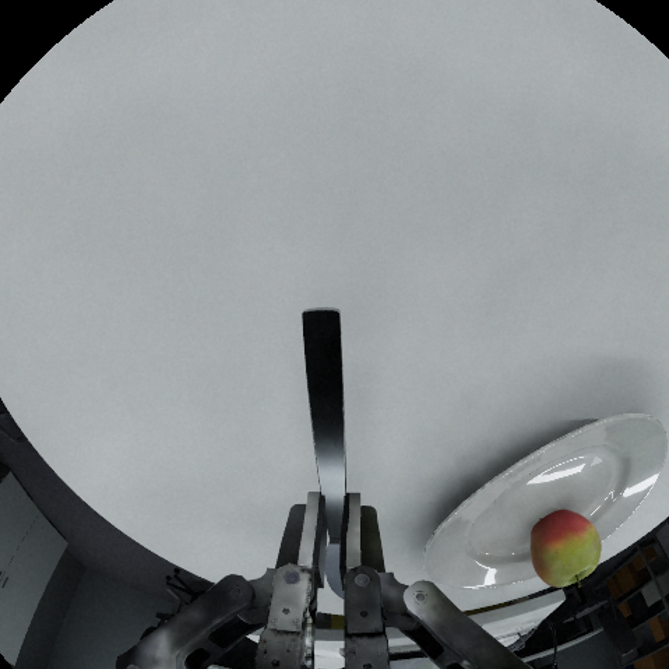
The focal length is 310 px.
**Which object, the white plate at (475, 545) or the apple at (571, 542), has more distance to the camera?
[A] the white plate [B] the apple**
A

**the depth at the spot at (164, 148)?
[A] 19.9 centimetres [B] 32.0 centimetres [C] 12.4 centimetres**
C

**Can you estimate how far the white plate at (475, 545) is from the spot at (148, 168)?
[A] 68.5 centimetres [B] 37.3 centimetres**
B

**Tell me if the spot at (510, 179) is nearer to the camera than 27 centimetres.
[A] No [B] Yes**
B

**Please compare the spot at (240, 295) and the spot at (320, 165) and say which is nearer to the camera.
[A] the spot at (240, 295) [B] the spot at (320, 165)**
B

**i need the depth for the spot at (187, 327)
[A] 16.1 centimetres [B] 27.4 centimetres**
A

